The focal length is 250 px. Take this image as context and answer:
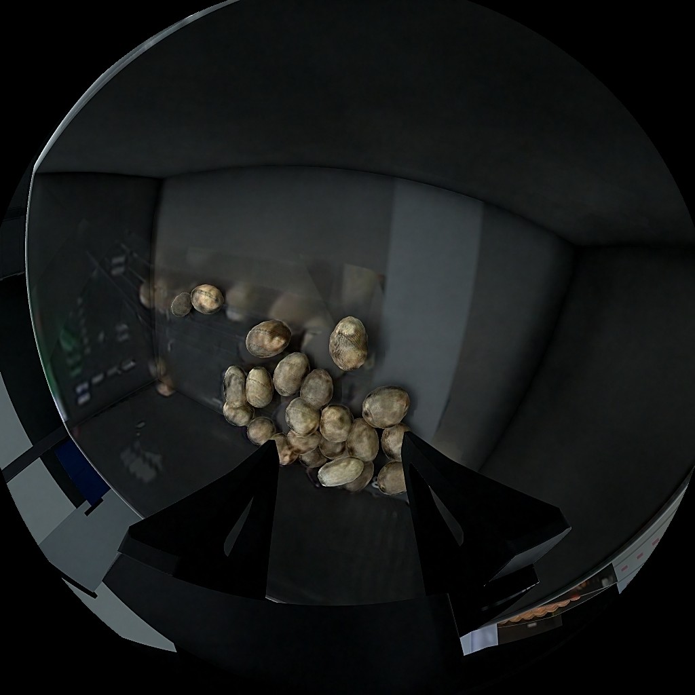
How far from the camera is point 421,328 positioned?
253mm

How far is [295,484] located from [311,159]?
373 millimetres

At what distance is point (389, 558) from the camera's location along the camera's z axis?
212mm

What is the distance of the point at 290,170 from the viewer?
0.742 feet

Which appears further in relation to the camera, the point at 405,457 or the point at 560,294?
the point at 560,294

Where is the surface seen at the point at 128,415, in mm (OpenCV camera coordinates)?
(-357, 111, 293)

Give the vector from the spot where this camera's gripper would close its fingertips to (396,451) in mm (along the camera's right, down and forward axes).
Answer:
(59, 74, 162)

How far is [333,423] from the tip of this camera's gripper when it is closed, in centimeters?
17.3

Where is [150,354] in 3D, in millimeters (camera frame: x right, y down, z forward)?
(-364, 13, 369)

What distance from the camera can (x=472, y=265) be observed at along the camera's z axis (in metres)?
0.219

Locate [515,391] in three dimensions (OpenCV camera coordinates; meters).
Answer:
(0.196, 0.051, 0.248)

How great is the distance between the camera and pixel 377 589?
17.5cm

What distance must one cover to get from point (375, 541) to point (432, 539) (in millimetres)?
222

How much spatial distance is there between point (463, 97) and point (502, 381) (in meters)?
0.269

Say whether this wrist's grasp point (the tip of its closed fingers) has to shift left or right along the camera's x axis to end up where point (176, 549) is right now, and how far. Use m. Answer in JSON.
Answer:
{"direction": "left", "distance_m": 0.031}

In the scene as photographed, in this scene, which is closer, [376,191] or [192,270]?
[376,191]

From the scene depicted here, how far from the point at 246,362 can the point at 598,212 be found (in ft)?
1.309

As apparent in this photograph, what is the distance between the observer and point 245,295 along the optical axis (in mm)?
290

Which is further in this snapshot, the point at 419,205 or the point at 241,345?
the point at 241,345

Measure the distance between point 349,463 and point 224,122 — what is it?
34.0cm

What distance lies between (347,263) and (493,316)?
0.530 feet

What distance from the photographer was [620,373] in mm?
104

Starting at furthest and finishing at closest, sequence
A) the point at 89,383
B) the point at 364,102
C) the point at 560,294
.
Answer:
1. the point at 89,383
2. the point at 560,294
3. the point at 364,102

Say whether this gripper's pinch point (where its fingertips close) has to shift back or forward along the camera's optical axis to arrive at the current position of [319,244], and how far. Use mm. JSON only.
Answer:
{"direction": "forward", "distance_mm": 141}

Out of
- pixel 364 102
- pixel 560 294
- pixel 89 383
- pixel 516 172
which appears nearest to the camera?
pixel 364 102

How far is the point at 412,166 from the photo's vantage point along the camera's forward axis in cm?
16.7

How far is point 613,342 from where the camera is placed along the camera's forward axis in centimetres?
11.6
